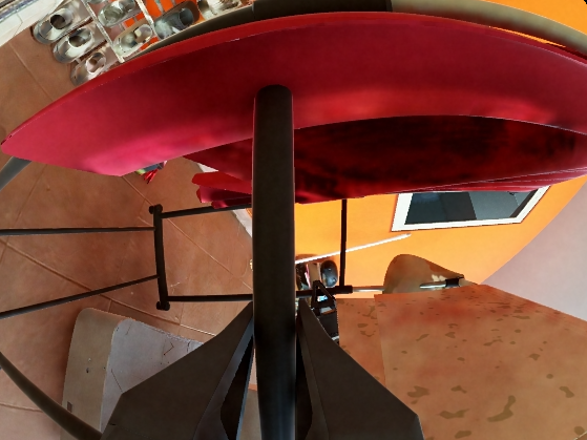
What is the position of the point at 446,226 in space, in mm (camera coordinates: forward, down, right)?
(1684, 39, 1141)

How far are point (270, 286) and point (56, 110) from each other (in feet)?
0.404

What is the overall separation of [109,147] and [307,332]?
5.01 inches

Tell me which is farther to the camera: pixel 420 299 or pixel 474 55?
pixel 420 299

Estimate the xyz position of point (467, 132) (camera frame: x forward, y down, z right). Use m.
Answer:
(0.155, -0.066, 0.130)

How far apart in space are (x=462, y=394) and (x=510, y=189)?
1.995 feet

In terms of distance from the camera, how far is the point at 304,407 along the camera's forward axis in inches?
3.02

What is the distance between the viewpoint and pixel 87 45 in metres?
0.476

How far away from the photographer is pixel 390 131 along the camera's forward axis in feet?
0.535

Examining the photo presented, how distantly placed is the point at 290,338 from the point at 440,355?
0.765ft

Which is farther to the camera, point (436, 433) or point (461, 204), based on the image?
point (461, 204)

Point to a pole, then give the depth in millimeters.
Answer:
[273,207], 87 millimeters

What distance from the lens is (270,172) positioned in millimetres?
88

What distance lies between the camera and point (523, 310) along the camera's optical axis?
0.259 m

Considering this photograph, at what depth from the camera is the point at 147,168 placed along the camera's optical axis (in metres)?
0.808

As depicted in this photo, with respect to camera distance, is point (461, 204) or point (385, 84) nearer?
point (385, 84)

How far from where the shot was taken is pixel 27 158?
0.094 meters

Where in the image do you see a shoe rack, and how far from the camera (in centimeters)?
[100, 25], 42.1 centimeters

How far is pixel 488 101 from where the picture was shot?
0.099 metres
